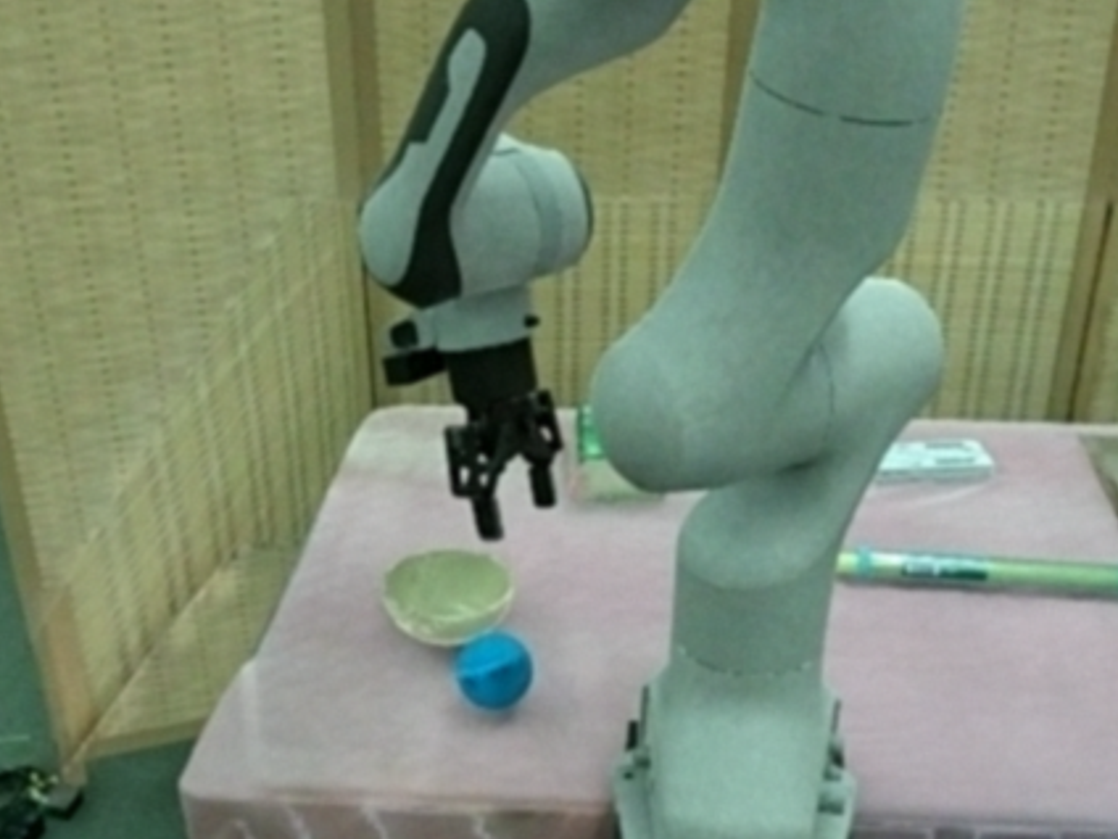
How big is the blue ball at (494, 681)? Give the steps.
Real span: about 6.3 cm
Edges: (494, 633), (494, 709)
Apparent span = 709 - 633 = 76 px
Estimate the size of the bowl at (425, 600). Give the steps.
Real span: about 11.5 cm
Edges: (382, 597), (513, 597)
Apparent span = 513 - 382 = 131 px
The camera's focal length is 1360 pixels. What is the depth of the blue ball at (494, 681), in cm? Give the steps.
Depth = focal length * real span / apparent span = 1360 * 6.3 / 76 = 112.7 cm
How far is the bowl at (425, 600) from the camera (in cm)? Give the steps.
Depth = focal length * real span / apparent span = 1360 * 11.5 / 131 = 119.4 cm
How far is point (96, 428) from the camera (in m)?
1.883
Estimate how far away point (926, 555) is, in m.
1.330
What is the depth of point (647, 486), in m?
0.820
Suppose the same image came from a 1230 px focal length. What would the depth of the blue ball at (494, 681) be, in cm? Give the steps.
Depth = focal length * real span / apparent span = 1230 * 6.3 / 76 = 102.0 cm
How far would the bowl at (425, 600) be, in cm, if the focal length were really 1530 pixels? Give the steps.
Depth = focal length * real span / apparent span = 1530 * 11.5 / 131 = 134.3 cm
